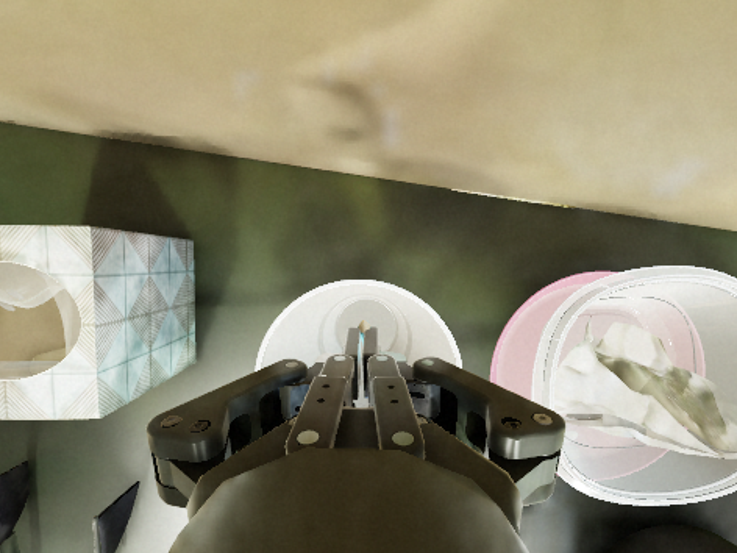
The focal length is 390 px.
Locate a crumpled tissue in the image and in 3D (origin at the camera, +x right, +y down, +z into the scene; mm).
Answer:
(594, 392), at (182, 95, 302)

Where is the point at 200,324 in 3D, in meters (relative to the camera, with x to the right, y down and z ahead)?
(-0.155, 0.046, 0.354)

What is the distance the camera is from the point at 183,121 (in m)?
0.276

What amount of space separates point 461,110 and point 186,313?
275mm

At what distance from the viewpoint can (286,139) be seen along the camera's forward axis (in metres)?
0.283

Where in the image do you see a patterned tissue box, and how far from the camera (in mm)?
[124,299], 250 mm

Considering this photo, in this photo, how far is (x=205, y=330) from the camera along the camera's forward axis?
0.354 m

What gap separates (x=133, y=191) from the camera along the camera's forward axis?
0.353 m

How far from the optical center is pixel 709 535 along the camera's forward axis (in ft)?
1.094

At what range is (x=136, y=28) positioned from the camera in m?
0.163

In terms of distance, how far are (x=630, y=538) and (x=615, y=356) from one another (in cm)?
19.0

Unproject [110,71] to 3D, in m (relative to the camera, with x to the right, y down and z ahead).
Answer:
(-0.134, -0.106, 0.210)

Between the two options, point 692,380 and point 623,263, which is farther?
point 623,263

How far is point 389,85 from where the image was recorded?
0.177 meters

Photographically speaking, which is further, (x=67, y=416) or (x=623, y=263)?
(x=623, y=263)

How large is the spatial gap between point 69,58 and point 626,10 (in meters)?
0.242

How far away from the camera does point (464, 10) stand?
4.79 inches

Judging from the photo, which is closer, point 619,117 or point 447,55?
point 447,55

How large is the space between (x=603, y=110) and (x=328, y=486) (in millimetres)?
185
